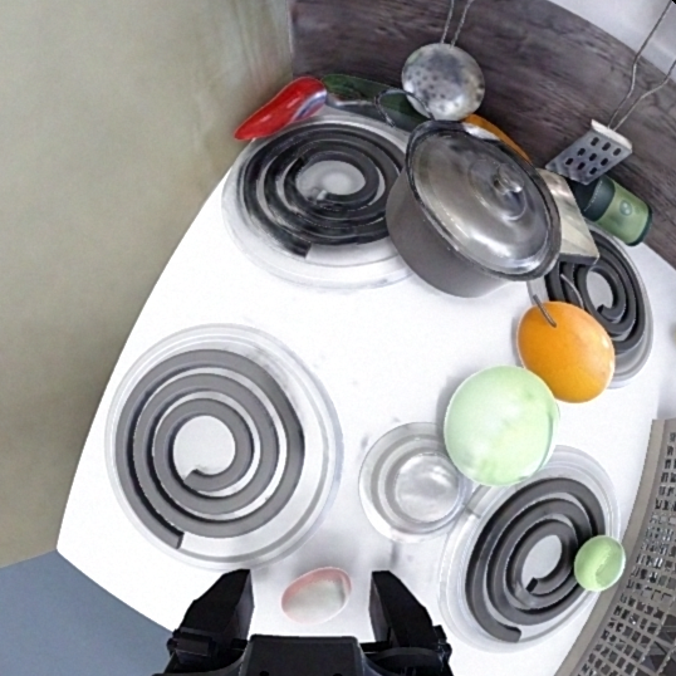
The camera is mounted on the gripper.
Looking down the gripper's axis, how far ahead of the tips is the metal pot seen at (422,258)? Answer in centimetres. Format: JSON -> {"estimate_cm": 2.2}
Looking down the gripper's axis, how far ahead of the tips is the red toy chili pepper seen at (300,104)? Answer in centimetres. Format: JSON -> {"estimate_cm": 4.5}
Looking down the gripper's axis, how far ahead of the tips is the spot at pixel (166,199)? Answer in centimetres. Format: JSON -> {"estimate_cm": 2.8}
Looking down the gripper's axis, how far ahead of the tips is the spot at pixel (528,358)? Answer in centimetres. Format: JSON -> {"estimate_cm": 2.3}
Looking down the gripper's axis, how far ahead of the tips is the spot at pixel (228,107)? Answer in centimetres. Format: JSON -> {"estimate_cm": 3.2}
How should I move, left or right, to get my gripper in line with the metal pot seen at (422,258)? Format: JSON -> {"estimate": "right"}
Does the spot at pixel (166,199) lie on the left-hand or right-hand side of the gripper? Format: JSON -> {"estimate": "left"}
